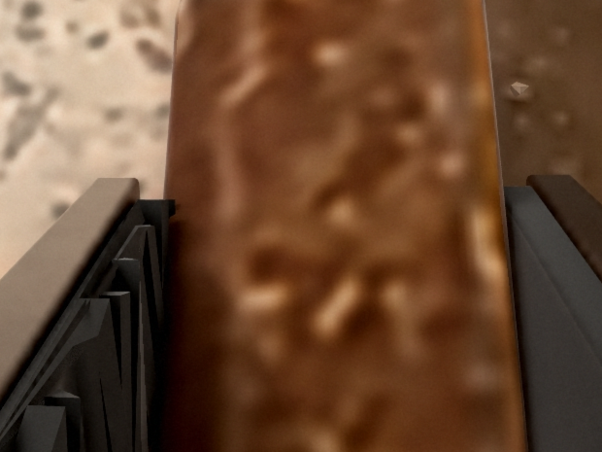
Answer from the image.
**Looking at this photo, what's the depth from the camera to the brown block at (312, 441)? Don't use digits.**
seventy millimetres

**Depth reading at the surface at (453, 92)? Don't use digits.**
seventy-nine millimetres

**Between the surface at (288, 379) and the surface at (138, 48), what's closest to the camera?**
the surface at (288, 379)

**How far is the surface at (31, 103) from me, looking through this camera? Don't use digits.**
one hundred seventeen millimetres

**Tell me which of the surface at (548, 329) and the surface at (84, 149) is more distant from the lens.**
the surface at (84, 149)

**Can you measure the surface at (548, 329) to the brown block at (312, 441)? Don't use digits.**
twenty millimetres

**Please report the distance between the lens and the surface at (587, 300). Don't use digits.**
fifty-nine millimetres

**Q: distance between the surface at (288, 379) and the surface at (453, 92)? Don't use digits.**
twenty-seven millimetres

